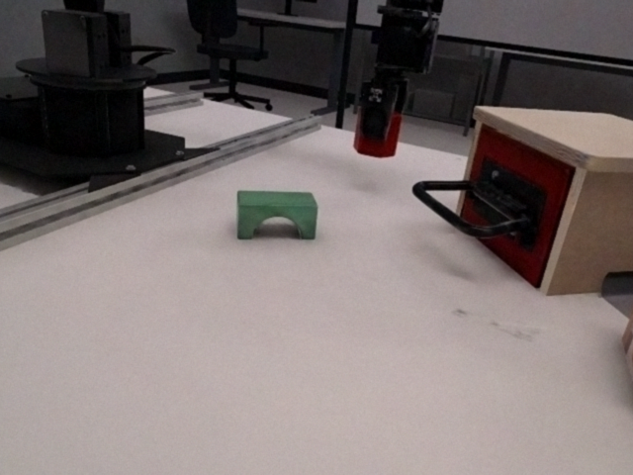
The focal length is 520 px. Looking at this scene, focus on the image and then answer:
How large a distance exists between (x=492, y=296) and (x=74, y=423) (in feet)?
0.86

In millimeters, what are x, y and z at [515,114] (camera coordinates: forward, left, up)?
(420, -163, 101)

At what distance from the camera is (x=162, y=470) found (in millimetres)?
206

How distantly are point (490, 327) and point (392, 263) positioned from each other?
9.2 cm

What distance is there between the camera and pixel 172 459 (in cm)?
21.1

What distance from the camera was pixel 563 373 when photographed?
0.927 feet

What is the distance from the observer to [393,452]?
223mm

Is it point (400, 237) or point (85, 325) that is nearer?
point (85, 325)

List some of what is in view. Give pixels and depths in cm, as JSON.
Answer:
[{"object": "red hexagonal block", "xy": [364, 148], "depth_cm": 49.7}, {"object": "wooden drawer box", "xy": [615, 205], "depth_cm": 34.0}, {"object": "black drawer handle", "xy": [516, 225], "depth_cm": 35.9}, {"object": "green block", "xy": [260, 207], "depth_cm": 39.2}]

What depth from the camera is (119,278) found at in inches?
13.15

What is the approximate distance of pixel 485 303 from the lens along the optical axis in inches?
13.60

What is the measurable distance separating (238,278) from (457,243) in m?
0.19

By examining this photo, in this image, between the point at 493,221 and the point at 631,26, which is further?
the point at 631,26

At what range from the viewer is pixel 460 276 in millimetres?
378

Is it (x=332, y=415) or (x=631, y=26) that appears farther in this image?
(x=631, y=26)

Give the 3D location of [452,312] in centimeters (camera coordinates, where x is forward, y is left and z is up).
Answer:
(33.1, -8.7, -4.8)

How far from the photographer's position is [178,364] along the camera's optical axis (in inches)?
10.38

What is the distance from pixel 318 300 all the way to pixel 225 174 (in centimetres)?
25.1
